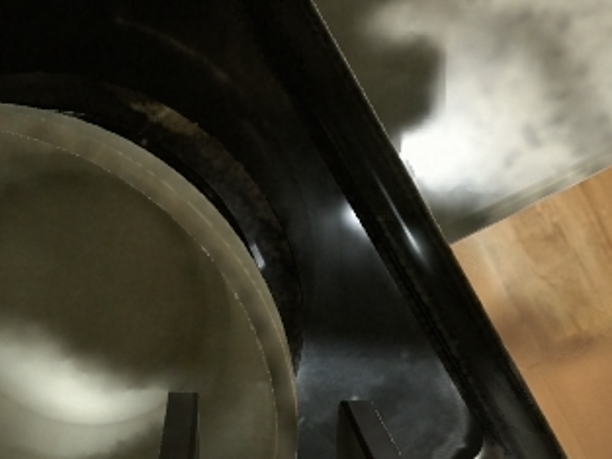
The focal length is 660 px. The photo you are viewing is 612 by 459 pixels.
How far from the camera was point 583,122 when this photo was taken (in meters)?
0.275

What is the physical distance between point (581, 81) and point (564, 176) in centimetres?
3.8

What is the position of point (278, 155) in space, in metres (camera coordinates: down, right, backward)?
(-0.026, -0.010, -0.233)

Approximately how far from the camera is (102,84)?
0.730 ft

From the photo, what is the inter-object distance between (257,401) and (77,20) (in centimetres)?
14.1

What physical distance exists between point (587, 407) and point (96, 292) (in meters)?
1.238

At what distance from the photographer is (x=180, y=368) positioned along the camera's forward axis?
0.233 metres

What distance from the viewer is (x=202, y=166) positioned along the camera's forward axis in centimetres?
23.0

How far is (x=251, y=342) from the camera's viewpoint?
191 millimetres

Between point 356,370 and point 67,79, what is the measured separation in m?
0.152

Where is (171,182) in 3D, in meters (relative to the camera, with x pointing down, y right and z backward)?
(-0.010, -0.030, -0.141)

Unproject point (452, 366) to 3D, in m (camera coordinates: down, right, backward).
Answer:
(0.049, 0.051, -0.255)

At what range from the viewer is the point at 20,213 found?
217mm

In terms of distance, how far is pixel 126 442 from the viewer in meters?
0.232

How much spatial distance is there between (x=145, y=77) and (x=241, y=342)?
0.320ft

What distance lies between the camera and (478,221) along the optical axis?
0.944 ft

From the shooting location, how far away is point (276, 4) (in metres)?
0.208

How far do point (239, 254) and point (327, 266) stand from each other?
10.2 cm
